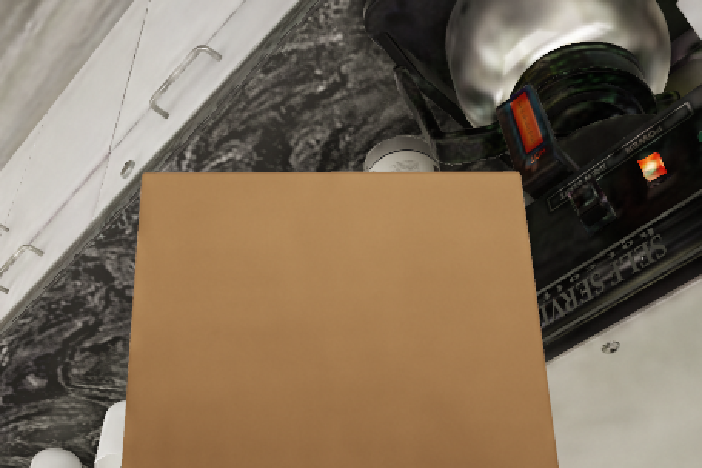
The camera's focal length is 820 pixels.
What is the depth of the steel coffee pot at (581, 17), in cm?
62.2
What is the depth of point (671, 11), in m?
0.71
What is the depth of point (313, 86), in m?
0.80
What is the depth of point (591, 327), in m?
0.38
